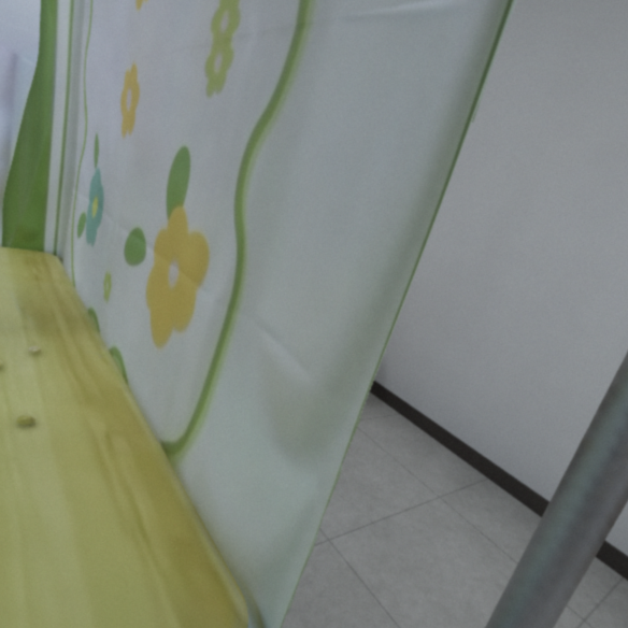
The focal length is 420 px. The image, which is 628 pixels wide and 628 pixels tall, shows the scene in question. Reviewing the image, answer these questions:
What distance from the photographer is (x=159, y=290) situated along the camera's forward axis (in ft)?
1.53

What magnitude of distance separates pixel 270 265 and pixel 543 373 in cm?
180.7

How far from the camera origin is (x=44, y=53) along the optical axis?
0.90 metres

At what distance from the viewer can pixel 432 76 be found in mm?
215

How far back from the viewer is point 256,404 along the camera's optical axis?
0.994ft

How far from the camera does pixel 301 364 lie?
0.28 metres

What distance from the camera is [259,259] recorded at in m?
0.32

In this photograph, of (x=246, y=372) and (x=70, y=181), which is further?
(x=70, y=181)

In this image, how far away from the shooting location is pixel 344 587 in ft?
3.79

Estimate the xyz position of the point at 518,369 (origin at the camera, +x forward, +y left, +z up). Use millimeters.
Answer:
(1851, -929, -257)

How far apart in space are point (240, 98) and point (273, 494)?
11.86 inches

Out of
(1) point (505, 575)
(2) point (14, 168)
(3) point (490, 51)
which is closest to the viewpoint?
(3) point (490, 51)

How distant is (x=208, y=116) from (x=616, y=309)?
172.8cm

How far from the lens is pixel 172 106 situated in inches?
17.85

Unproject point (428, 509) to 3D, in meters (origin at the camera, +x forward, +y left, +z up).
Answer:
(1.590, -0.454, -0.778)

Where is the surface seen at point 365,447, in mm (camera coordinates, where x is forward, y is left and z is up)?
(1922, -241, -636)

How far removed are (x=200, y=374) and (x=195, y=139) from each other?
22.0 cm

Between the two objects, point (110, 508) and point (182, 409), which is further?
point (182, 409)

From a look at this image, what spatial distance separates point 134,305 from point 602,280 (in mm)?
1741

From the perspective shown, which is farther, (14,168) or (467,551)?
(467,551)

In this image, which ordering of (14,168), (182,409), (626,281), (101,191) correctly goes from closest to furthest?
1. (182,409)
2. (101,191)
3. (14,168)
4. (626,281)

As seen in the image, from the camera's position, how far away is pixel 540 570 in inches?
6.82

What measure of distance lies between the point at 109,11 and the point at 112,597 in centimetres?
74.7
